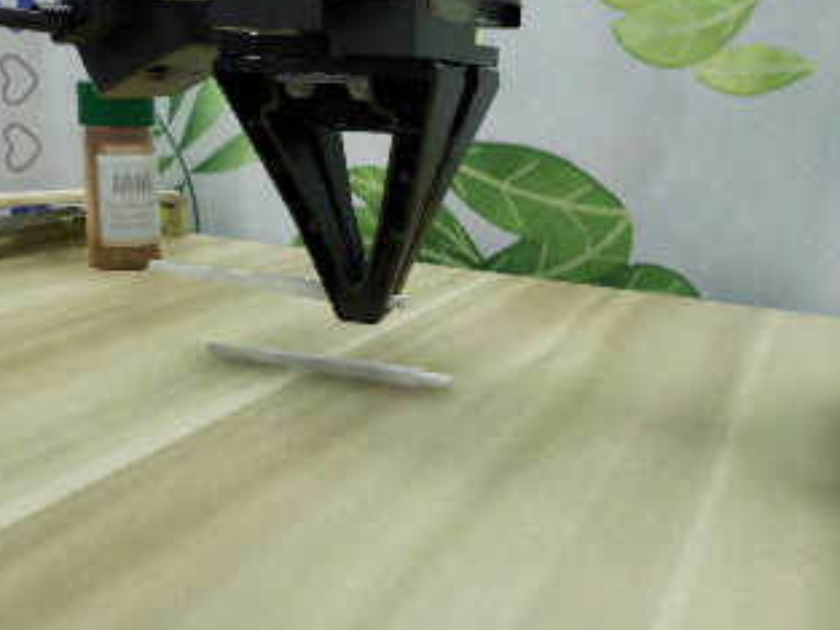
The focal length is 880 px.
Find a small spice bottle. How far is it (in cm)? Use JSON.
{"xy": [116, 202], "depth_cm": 43.2}
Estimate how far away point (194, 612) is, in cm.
16.6
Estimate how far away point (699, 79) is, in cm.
41.5
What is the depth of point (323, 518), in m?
0.20
